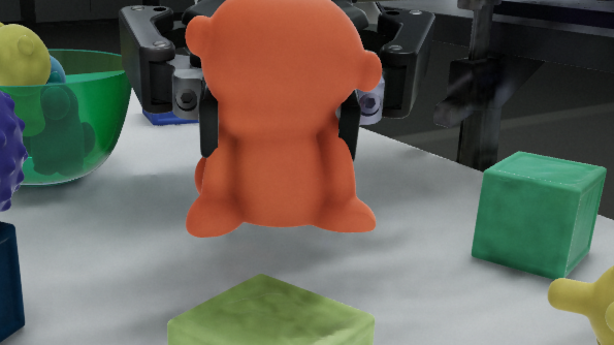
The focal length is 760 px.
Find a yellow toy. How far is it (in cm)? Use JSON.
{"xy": [11, 53], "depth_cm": 48.8}
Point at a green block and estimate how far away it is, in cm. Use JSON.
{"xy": [535, 190], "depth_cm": 42.0}
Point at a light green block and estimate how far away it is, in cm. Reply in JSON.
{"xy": [265, 337], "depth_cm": 25.9}
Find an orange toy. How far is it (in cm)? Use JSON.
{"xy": [296, 80], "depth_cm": 23.9}
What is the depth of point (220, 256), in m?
0.453
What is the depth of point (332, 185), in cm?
26.0
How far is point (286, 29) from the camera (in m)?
0.234
